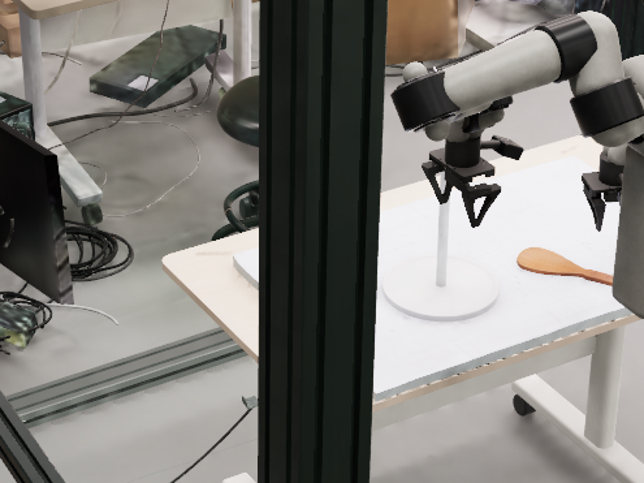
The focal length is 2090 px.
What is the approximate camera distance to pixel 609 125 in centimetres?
298.9

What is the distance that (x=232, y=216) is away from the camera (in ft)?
15.931

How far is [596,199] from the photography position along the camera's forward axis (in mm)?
3652

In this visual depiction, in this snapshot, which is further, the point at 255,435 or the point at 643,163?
the point at 255,435

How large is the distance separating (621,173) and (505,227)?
371 mm

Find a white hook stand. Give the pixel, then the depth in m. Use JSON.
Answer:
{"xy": [469, 285], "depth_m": 3.736}

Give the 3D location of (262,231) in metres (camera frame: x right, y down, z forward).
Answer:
(-0.054, -0.009, 1.874)

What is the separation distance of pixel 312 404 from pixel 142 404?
8.725 feet

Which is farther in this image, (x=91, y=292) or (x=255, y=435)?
(x=91, y=292)

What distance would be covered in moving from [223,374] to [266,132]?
2849 mm

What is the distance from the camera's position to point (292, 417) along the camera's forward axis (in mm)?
1921

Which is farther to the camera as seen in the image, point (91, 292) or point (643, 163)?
point (91, 292)

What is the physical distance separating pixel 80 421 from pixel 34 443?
175.7 centimetres

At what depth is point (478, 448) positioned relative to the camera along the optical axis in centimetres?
441.9

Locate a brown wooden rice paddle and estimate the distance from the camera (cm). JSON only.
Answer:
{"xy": [540, 255], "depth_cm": 383.4}

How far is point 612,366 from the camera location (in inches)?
164.27

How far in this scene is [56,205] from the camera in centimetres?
473.9

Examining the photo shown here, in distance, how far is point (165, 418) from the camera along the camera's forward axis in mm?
4488

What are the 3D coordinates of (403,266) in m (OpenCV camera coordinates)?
(0.149, 0.045, 3.792)
